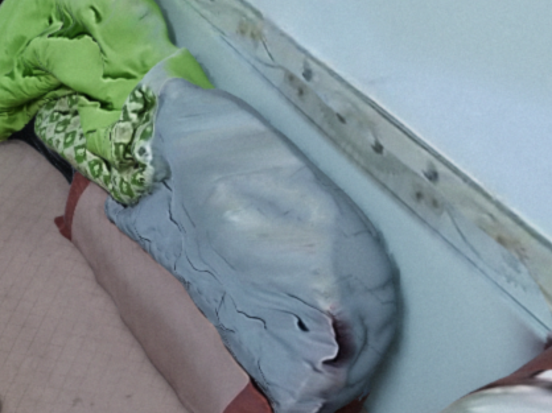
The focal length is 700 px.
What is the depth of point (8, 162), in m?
1.841
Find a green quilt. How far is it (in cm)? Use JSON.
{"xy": [44, 63], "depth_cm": 162.8}
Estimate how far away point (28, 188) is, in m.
1.800
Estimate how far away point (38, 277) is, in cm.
163.2
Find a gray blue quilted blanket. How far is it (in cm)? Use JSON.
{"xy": [211, 205], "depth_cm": 120.4}
